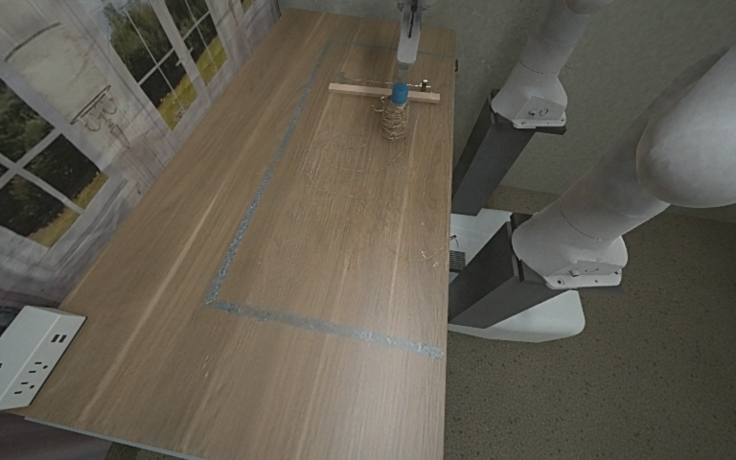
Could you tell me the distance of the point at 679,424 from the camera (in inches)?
46.54

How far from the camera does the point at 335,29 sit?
3.568ft

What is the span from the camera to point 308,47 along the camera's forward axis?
3.311 feet

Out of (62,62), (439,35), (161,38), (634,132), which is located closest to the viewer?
(634,132)

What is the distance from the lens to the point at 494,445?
111.8 centimetres

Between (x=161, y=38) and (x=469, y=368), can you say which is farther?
(x=469, y=368)

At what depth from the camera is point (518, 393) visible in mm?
1216

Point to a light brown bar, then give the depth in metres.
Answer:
[346, 90], 0.861 metres

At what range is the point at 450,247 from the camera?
119.9 cm

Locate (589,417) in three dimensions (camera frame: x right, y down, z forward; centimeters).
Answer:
(96.7, 81.7, 118.1)

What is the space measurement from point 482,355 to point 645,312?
94.0cm

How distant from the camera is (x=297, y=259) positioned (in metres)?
0.577

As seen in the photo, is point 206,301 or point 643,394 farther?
point 643,394

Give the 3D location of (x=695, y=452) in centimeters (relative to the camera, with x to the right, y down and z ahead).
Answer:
(136.9, 93.2, 113.3)

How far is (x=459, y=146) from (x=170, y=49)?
141.9cm

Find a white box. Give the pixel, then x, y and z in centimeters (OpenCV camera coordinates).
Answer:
(36, 359), at (-53.4, 20.9, 43.7)

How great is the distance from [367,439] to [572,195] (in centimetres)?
52.1

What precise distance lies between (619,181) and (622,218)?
0.057m

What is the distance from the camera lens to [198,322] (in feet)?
1.655
